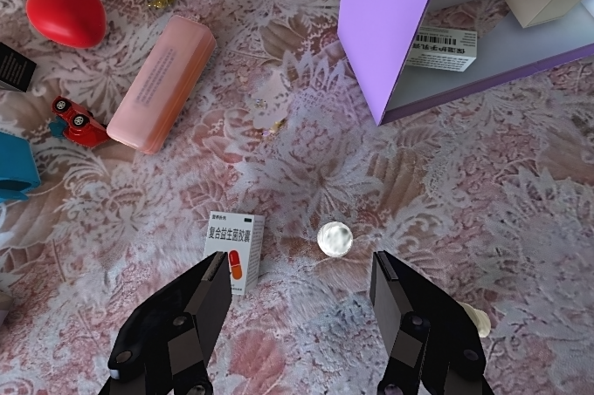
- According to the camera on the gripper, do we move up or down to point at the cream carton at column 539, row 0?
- up
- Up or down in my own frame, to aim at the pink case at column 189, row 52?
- up
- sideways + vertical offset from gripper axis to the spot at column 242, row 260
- left by 52 mm, then down by 46 mm
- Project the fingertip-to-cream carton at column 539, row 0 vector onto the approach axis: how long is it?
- 201 mm
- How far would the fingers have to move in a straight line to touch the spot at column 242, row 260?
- 101 mm
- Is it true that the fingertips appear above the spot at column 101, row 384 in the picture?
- yes
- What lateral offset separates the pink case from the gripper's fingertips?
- left by 119 mm
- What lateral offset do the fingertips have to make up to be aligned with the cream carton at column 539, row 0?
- right by 251 mm
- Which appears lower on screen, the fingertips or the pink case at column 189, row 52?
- the fingertips
